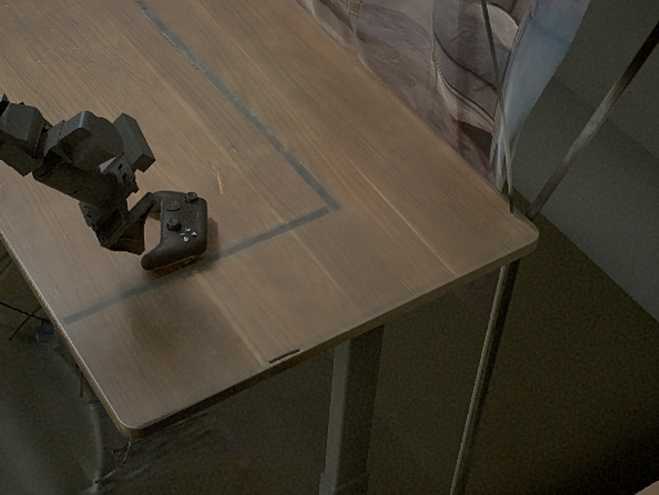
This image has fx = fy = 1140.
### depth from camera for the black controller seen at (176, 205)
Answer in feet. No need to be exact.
about 6 ft

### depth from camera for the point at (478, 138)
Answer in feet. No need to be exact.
about 6 ft

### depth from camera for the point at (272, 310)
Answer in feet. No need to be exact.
about 6 ft

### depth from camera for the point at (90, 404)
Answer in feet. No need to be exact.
about 9 ft

